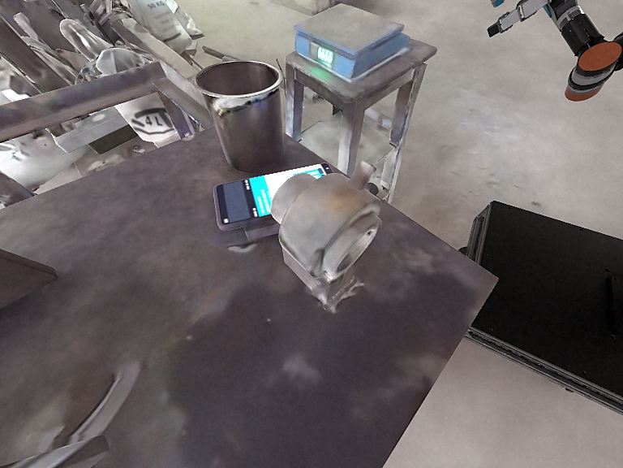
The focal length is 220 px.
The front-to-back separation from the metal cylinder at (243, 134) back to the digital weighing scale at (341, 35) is 0.293 m.
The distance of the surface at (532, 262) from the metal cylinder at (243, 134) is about 0.960 m.
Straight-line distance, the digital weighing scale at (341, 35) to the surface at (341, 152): 0.294 m.
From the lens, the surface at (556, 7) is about 0.557 m away.
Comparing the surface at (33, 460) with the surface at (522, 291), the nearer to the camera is the surface at (33, 460).
